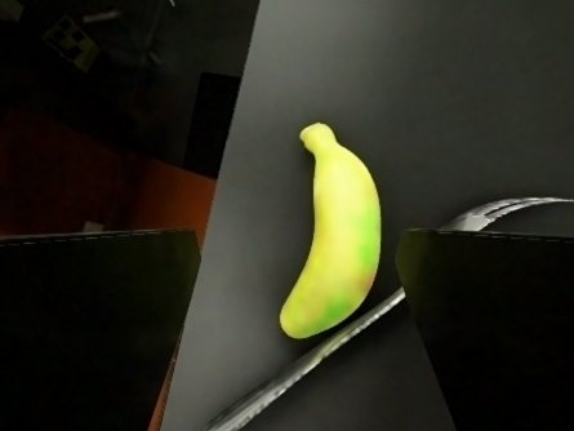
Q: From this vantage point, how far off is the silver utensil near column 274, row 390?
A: Approximately 0.138 meters.
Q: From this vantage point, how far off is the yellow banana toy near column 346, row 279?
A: Approximately 0.133 meters.
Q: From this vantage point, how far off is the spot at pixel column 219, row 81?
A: Approximately 0.990 meters.
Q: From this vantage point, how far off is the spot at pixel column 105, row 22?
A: Approximately 1.045 meters.
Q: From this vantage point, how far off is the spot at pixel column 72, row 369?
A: Approximately 0.043 meters.
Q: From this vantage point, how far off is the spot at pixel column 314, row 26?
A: Approximately 0.185 meters.
